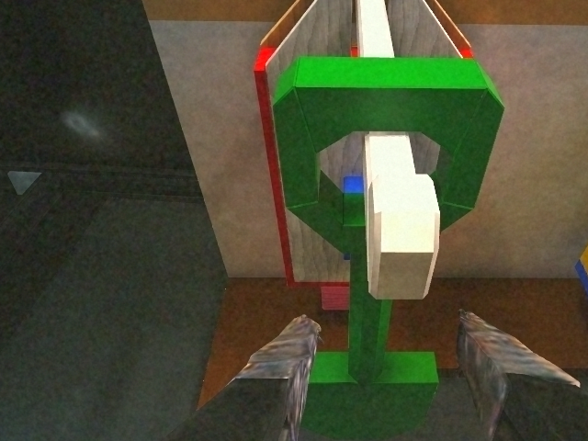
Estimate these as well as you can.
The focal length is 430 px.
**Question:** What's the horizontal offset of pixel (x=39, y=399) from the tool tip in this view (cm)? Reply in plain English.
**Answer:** 18.6 centimeters left or so.

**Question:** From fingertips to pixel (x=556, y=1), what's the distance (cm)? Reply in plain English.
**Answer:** Something like 14.0 centimeters.

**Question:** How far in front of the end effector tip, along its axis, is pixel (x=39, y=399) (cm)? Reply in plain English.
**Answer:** Close to 6.3 centimeters.

